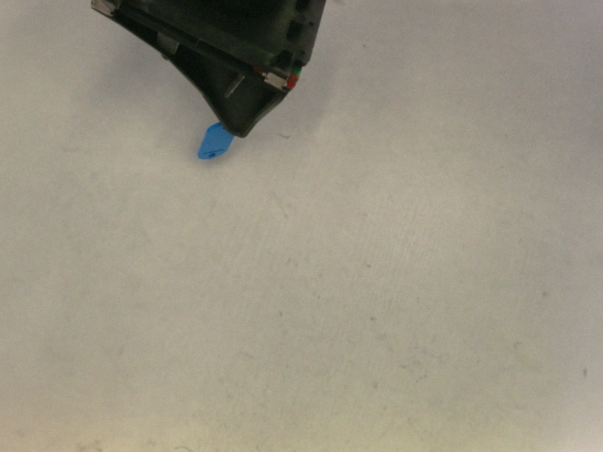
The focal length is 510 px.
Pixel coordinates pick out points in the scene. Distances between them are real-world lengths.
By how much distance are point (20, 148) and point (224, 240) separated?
0.542 feet

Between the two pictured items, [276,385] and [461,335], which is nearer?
[276,385]

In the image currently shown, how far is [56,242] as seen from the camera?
1.118 ft

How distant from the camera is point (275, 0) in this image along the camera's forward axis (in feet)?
0.724

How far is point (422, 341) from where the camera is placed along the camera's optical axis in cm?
35.9

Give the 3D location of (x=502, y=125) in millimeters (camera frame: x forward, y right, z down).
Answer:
(429, 163, -82)

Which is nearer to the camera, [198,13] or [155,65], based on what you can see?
[198,13]

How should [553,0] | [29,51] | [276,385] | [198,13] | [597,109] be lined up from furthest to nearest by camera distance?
[553,0] > [597,109] > [29,51] > [276,385] > [198,13]

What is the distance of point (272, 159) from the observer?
1.269 feet

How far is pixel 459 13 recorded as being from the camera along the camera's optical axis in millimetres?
462

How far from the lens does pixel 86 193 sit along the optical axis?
35.5 cm

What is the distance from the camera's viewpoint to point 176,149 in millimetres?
378

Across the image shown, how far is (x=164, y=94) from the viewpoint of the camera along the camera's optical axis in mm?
391

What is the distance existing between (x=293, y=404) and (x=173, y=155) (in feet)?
0.646

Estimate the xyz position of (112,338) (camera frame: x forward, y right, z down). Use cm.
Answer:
(32.6, -12.4, 7.4)

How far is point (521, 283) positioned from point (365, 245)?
0.383 feet

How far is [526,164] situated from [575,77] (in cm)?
10.3
